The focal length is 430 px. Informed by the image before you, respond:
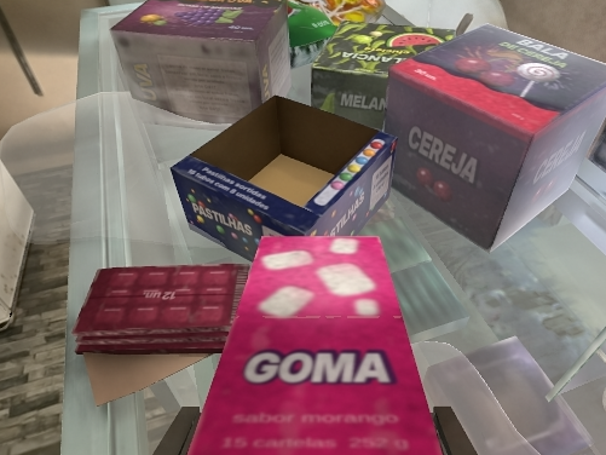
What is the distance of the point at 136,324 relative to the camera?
26.2 centimetres

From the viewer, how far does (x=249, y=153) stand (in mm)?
380

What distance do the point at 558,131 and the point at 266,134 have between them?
0.752ft

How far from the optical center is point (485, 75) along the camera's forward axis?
0.988ft

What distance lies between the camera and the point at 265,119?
38.1cm

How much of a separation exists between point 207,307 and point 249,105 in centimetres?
22.8

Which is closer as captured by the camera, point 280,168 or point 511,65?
point 511,65

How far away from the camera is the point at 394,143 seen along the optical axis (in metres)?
0.33

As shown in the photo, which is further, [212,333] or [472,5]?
[472,5]

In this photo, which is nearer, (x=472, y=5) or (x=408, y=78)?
(x=408, y=78)

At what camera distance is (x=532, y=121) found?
25.8cm

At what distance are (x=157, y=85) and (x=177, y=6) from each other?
8.2 cm

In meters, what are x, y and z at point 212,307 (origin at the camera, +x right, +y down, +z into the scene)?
(-0.056, 0.050, 0.268)

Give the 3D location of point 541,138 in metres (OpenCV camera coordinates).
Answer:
(0.145, -0.054, 0.260)

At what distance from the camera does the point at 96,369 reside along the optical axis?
262mm

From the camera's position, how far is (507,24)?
1611mm
